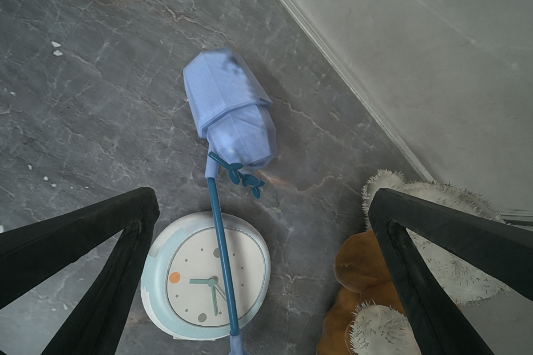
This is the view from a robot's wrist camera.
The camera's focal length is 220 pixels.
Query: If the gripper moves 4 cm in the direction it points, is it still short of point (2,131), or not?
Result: Yes
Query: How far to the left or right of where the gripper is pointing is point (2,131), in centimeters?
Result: left 19.8
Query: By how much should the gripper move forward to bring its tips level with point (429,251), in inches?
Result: 1.8
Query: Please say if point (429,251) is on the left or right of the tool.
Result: right
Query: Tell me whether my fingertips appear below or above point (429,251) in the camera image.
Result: Above
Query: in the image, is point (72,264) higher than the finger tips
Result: No
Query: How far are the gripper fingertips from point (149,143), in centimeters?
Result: 15.3
